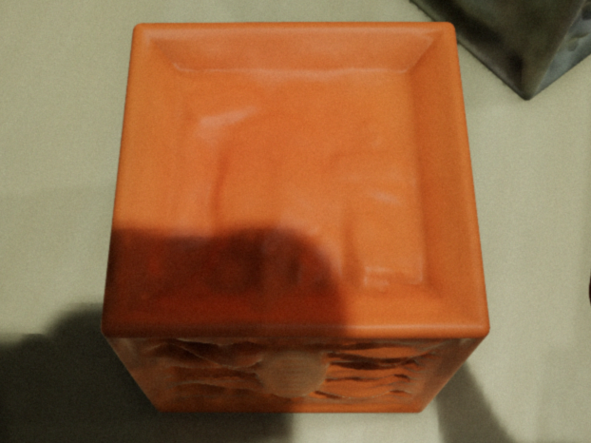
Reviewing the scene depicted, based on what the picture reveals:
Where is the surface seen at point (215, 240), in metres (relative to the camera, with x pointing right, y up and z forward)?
(-0.012, -0.003, 0.113)

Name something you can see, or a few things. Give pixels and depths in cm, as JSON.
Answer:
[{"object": "orange block", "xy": [343, 211], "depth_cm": 11.4}]

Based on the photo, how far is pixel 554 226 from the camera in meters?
0.17

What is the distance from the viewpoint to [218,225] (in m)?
0.11

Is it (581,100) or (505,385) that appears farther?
(581,100)

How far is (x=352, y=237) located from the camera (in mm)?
112

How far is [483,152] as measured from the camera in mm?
177

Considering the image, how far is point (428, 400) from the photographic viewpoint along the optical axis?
141 mm

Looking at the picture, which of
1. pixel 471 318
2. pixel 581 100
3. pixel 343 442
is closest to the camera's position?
pixel 471 318

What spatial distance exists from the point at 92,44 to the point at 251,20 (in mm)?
40

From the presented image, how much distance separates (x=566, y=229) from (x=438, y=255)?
2.78 inches

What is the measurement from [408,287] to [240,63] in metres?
0.05

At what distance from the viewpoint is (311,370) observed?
12.5cm

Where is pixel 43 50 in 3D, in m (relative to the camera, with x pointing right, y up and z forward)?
(-0.063, 0.043, 0.187)

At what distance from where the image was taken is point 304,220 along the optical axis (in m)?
0.11

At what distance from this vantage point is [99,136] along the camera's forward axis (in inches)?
6.97

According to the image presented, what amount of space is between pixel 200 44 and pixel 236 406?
0.230 ft

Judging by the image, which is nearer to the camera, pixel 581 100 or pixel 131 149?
pixel 131 149
